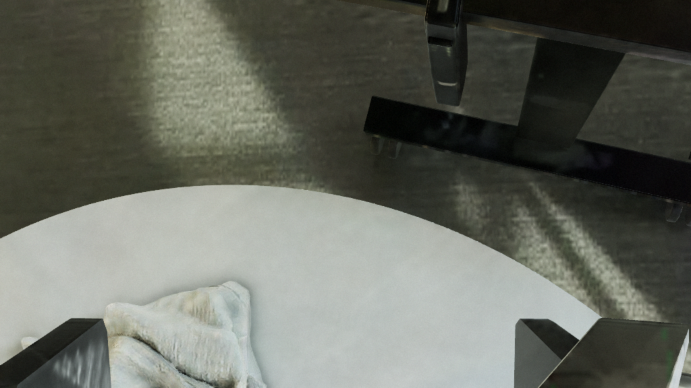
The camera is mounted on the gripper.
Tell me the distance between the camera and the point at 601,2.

It's roughly 18.5 in from the lens.

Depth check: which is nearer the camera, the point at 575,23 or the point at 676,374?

The nearer one is the point at 676,374.

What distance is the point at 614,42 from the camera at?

About 18.5 in from the camera.

